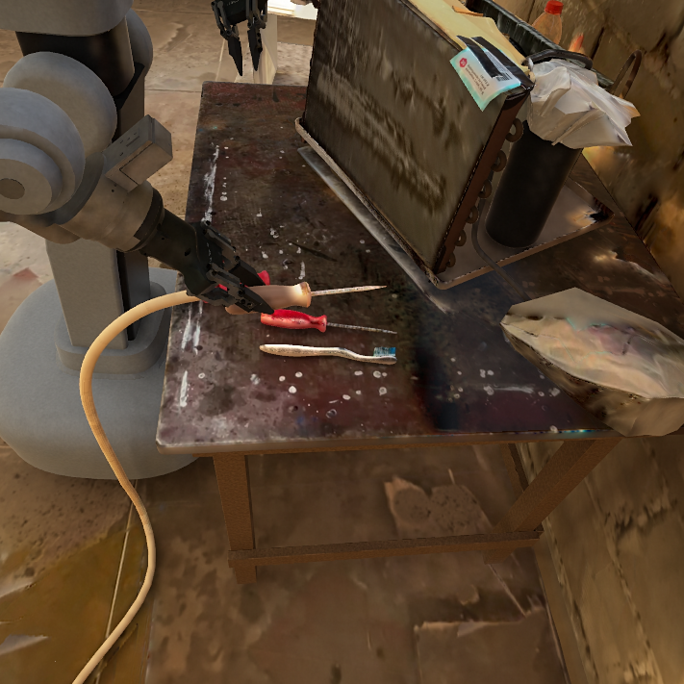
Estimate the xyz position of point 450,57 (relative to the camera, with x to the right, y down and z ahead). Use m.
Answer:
(0.127, -0.334, 0.637)

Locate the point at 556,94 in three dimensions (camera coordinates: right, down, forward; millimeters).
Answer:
(233, -268, 591)

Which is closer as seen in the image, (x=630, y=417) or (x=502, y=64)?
(x=502, y=64)

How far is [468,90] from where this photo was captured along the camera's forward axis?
61.0 centimetres

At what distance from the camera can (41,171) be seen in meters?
0.416

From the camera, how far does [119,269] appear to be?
3.404 ft

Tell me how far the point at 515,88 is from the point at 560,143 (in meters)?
0.152

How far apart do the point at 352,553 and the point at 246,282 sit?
26.22 inches

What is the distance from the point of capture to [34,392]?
3.892 ft

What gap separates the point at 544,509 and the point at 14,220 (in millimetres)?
989

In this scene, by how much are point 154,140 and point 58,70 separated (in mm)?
373

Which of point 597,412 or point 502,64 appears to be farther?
point 597,412

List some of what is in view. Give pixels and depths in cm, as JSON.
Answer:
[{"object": "crumpled white sheet", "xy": [585, 118], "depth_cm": 61.3}, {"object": "yellow hose", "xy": [164, 303], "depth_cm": 73.4}, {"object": "grey cable", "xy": [477, 250], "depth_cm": 79.2}, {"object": "sachet", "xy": [496, 77], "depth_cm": 59.6}, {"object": "red handled screwdriver", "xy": [289, 319], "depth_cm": 73.3}]

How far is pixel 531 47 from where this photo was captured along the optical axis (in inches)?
34.99

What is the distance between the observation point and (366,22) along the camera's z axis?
0.747 meters

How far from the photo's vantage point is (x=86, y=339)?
3.800 feet

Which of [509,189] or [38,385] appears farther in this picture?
[38,385]

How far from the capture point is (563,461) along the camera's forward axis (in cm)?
93.9
